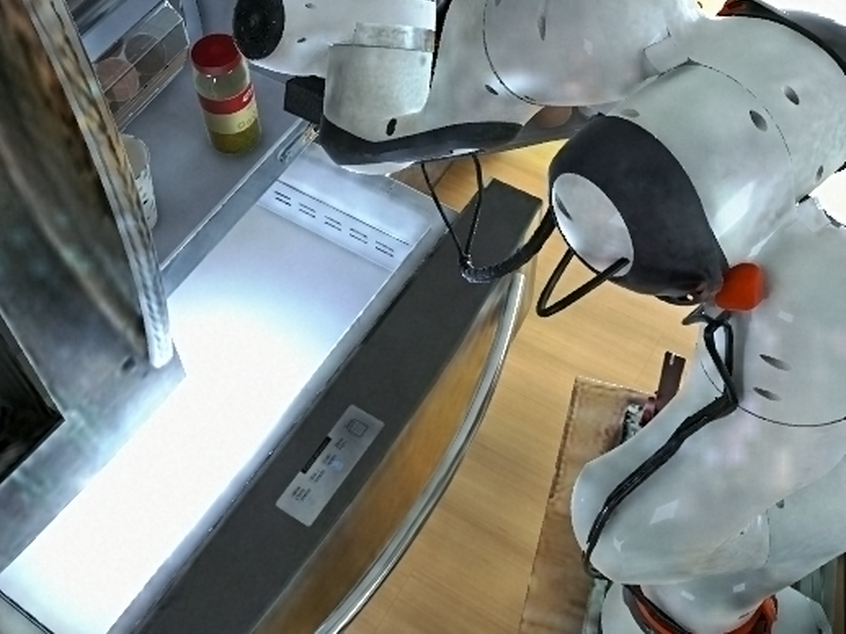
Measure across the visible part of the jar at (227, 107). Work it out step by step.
Physical size: about 6.8 cm
Edge pixels: (202, 112), (254, 102)
Size in pixels = sqrt((254 - 202)^2 + (112 - 102)^2) = 53 px
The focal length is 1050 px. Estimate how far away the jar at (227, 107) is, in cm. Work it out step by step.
Distance = focal length * physical size / size in pixels = 1050 * 6.8 / 53 = 134.7 cm
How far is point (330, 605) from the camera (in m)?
1.24
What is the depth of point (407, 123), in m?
0.85
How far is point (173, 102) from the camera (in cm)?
147.4
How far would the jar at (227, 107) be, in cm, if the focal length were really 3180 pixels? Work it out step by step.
Distance = focal length * physical size / size in pixels = 3180 * 6.8 / 53 = 408.0 cm
